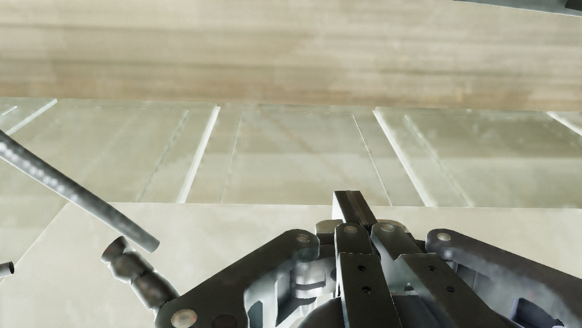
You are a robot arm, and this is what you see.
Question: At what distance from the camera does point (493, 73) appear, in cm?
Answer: 92.0 centimeters.

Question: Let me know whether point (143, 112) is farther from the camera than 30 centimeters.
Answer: Yes.

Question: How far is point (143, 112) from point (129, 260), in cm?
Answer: 71.0 centimeters.

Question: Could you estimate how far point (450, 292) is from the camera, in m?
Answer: 0.084 meters.

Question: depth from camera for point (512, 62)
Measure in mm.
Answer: 905 millimeters.

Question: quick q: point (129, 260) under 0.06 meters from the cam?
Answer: No.

